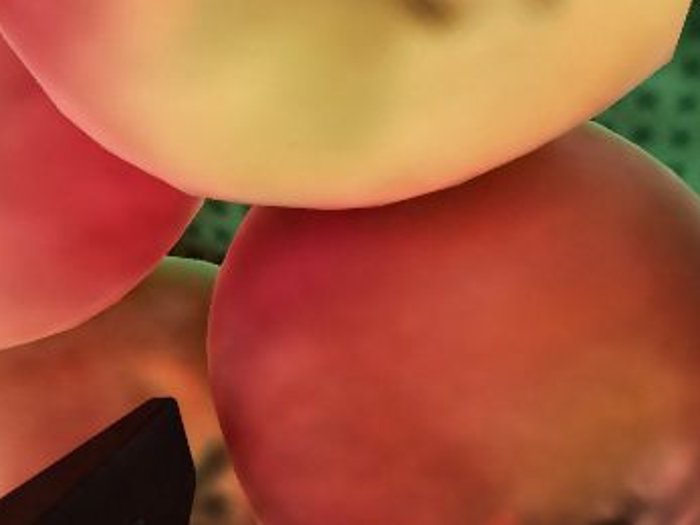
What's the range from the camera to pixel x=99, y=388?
~14.5 cm.

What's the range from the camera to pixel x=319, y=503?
~10.6 cm.

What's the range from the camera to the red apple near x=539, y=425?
~9.6 cm.

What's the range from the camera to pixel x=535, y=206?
~10.1 cm.

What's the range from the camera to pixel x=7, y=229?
~11.4 cm.

